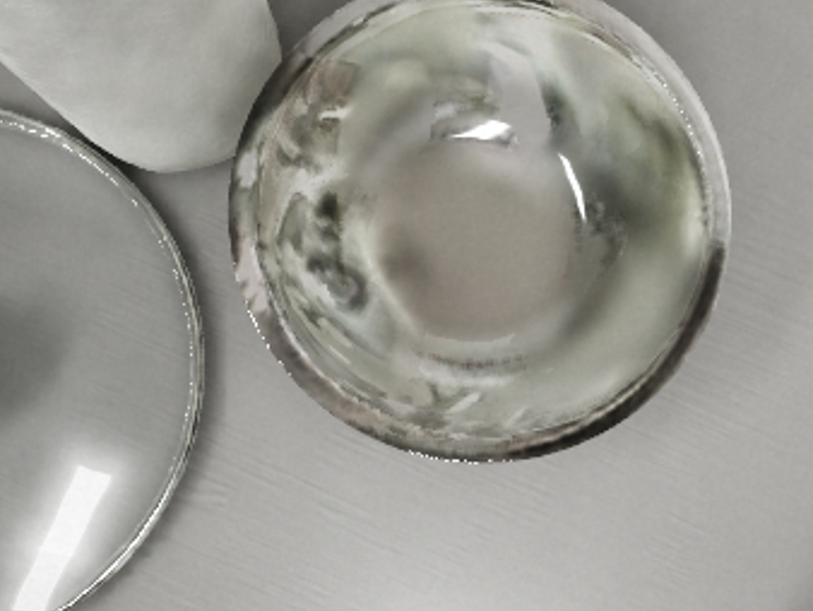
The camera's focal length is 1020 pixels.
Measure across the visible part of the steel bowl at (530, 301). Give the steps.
Real size: about 19.8 cm
Edges: (228, 216), (731, 216)
Size in the image = 731 - 228 = 503 px
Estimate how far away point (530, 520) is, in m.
0.462
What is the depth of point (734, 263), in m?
0.480
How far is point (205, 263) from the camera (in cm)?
47.4
